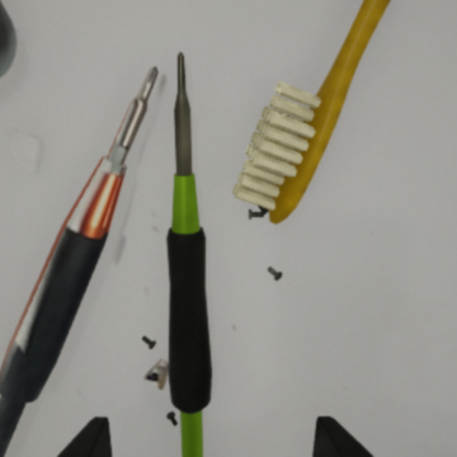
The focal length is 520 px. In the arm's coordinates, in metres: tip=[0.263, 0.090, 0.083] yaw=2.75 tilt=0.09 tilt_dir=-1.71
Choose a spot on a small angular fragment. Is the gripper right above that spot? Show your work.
Small angular fragment: pixel (160, 368)
Going straight down, the gripper lands at: (212, 356)
Offset right in the picture: about -0.013 m
Offset up in the picture: about -0.002 m
Picture right, in the arm's axes = (cos(yaw), sin(yaw)) = (cos(2.75), sin(2.75)) = (-0.924, 0.382)
Picture up, in the arm's axes = (-sin(yaw), cos(yaw)) = (-0.382, -0.924)
Move = offset right * picture right + offset up * picture up = -0.013 * (-0.924, 0.382) + (-0.002) * (-0.382, -0.924) = (0.013, -0.003) m
Target = tip + move = (0.263, 0.090) + (0.013, -0.003) = (0.276, 0.087) m
Length of the move = sqrt(0.013^2 + (-0.003)^2) = 0.013 m
Lined up (within 0.02 m)? 0.013 < 0.02, so yes
